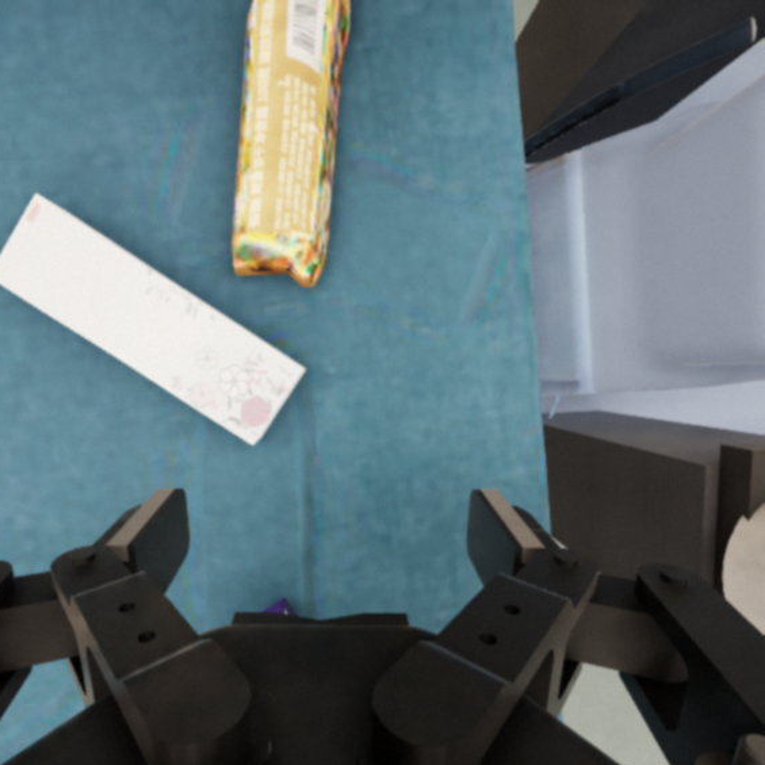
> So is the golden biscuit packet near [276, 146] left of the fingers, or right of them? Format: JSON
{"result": "left"}
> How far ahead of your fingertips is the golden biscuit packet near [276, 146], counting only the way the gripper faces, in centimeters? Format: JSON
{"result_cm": 18.3}
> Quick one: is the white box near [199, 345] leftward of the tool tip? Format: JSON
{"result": true}
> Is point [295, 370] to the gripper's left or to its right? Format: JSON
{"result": "left"}
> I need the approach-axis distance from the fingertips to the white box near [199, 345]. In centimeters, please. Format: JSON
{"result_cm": 16.2}
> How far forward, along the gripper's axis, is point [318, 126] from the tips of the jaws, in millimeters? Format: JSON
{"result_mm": 194}
